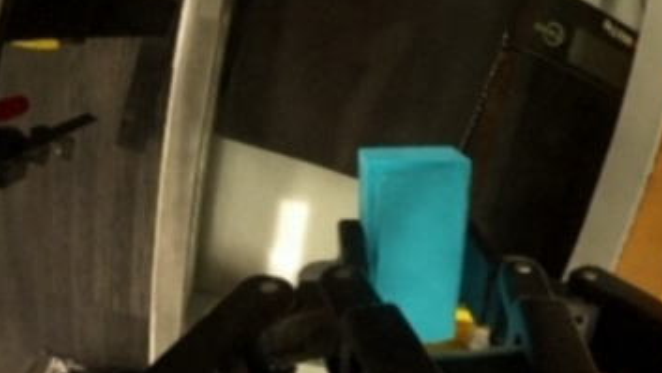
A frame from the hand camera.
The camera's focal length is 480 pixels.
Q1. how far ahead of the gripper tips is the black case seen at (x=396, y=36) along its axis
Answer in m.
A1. approximately 0.092 m

